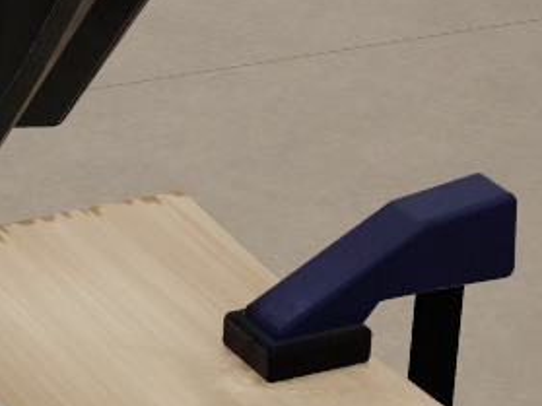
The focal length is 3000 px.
<question>Point 327,313 closer than point 135,14?</question>
<answer>No</answer>
<question>how far away is point 508,257 from the camera in this shot
[centimeters]</question>
<answer>81.4</answer>
<question>how far away is point 243,311 from the camera in this shot
[centimeters]</question>
<answer>79.8</answer>
<question>What's the depth to point 41,101? [centimeters]</question>
<answer>62.2</answer>
